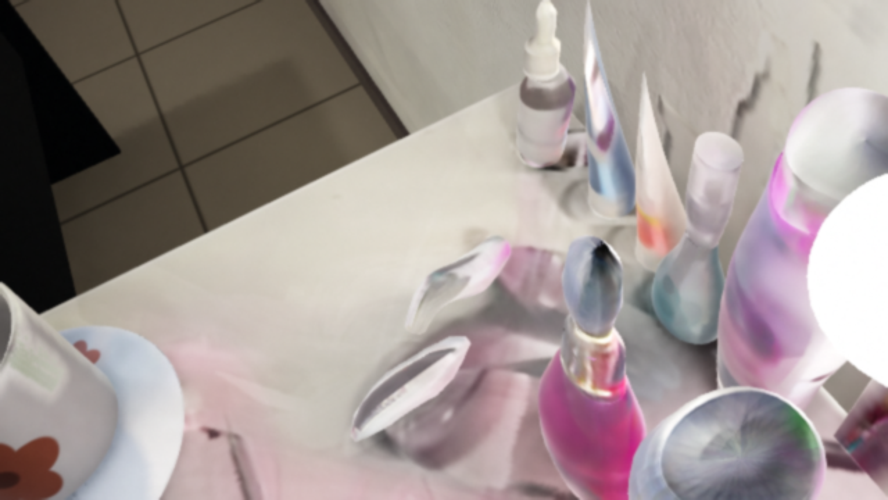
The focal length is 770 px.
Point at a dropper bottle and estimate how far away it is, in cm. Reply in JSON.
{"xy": [541, 63], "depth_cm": 40.5}
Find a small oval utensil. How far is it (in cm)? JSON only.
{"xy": [391, 403], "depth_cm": 33.8}
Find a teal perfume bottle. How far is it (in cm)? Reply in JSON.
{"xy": [693, 281], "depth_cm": 35.2}
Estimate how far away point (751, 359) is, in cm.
30.6
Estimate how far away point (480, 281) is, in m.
0.390
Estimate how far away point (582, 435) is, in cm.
28.0
